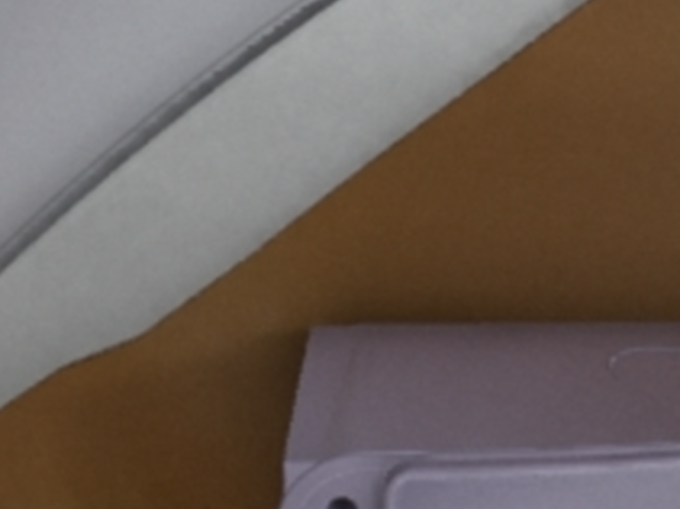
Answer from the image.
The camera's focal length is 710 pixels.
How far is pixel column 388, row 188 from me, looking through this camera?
4.6in
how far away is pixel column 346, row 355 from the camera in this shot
4.1in
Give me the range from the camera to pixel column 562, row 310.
4.7in
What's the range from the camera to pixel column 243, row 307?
4.8in
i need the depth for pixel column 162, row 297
5.0in
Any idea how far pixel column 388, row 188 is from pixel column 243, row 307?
1.3in
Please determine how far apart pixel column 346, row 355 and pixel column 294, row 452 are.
1.2in
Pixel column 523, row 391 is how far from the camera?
3.5in
